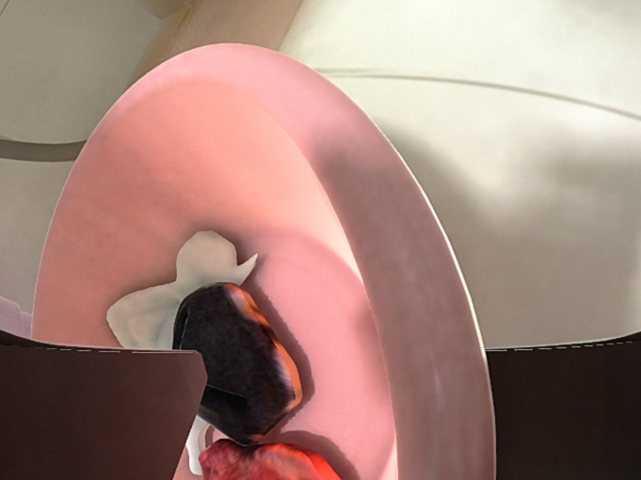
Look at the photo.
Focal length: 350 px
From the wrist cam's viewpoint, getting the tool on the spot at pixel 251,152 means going up.
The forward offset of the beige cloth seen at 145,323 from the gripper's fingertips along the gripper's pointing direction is 4.5 inches.
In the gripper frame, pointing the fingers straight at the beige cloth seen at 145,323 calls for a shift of 5.2 inches left and 3.1 inches down.
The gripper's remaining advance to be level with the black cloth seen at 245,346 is 2.6 inches.
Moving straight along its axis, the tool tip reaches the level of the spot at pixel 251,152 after 2.8 inches.
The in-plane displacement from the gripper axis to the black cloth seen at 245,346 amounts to 1.6 inches left and 2.0 inches down.
